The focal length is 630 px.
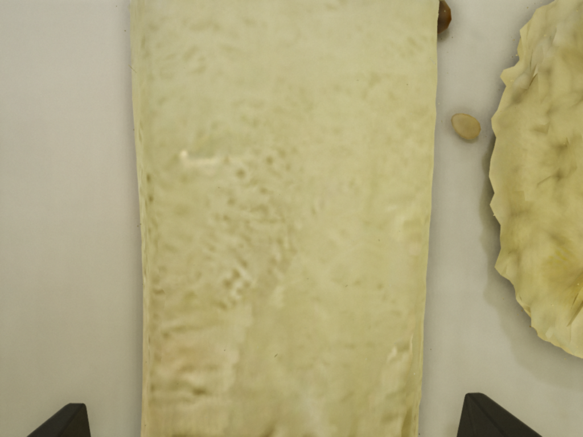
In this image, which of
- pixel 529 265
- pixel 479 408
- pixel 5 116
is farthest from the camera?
pixel 5 116

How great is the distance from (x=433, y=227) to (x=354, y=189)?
4.7cm

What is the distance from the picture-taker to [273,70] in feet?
0.37

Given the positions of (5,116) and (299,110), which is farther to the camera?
(5,116)

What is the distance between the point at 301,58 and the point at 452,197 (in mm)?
63

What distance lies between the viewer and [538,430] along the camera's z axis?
6.21 inches

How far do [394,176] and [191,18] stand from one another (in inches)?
1.88

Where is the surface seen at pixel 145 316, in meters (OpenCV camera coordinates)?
(-0.030, 0.020, 0.128)

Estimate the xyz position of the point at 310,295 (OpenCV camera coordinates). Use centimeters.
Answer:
(0.3, 1.4, 11.5)

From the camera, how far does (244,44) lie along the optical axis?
111 mm

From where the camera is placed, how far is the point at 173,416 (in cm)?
11.6

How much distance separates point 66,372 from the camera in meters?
0.15

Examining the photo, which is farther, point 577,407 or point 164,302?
point 577,407

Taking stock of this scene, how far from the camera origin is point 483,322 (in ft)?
0.52

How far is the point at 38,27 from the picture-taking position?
0.505 feet

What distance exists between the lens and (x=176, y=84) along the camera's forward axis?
4.58 inches

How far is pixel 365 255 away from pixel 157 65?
53 millimetres
